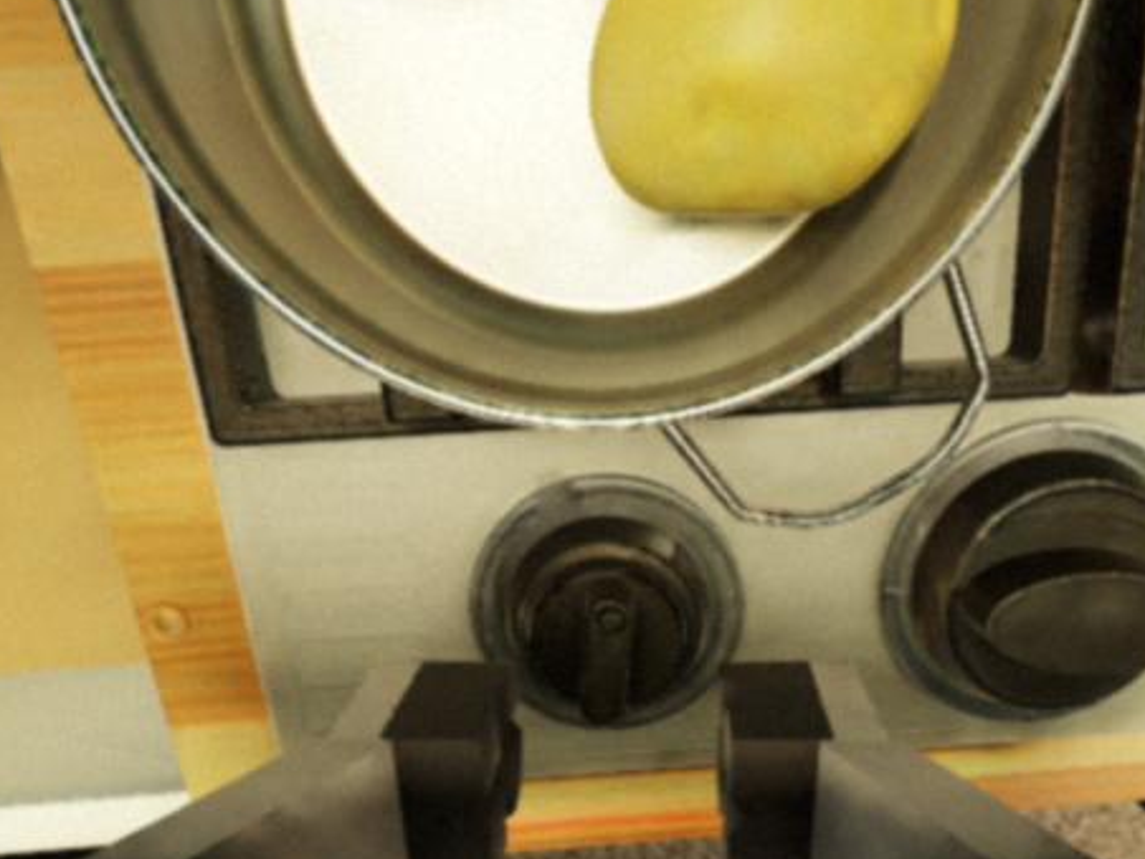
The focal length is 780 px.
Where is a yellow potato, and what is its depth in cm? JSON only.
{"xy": [753, 54], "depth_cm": 7.6}
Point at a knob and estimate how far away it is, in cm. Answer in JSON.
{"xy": [573, 637], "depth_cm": 13.0}
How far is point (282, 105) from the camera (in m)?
0.098
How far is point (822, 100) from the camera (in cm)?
7.7
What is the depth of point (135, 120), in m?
0.074
